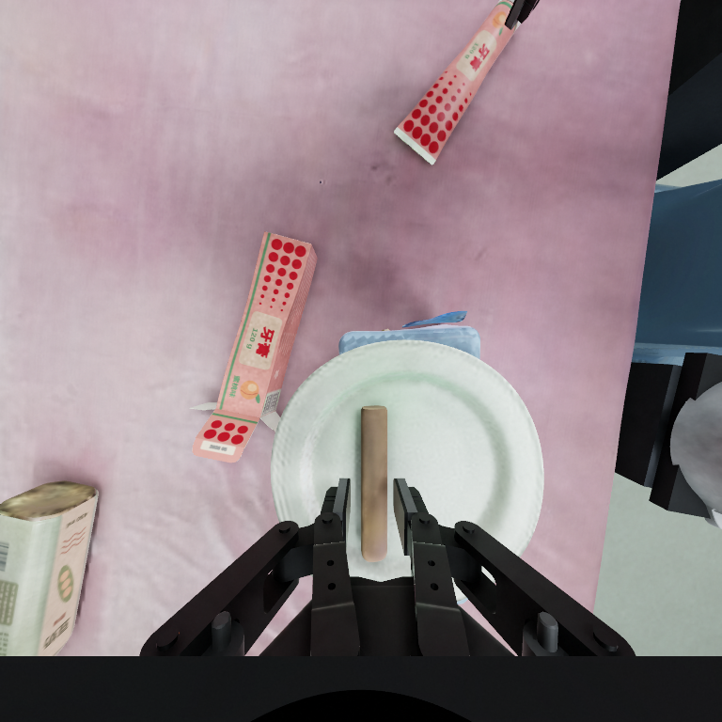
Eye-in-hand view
Relative to the camera, is the pink toothpaste tube at (426, 116) nearer than the brown wooden stick at (379, 468)?
No

Relative to the camera, is the surface at (369, 640) nearer than the surface at (557, 70)?
Yes

Relative to the camera, is the surface at (250, 381) nearer than the surface at (104, 571)?
Yes

In the actual world, the surface at (557, 70) is how far from the pink toothpaste tube at (426, 116) in mm?
It's about 150 millimetres.

The surface at (215, 321) closer than 600 millimetres to the lens?
Yes

what is distance of the surface at (679, 402) to the camera
Measure in mm.
The depth is 283 millimetres.

From the camera's point of view, is the surface at (343, 108) more than 700 millimetres away?
No

how far away is the brown wooden stick at (379, 468) from the surface at (104, 571)
Measure in mm.
Close to 372 millimetres.

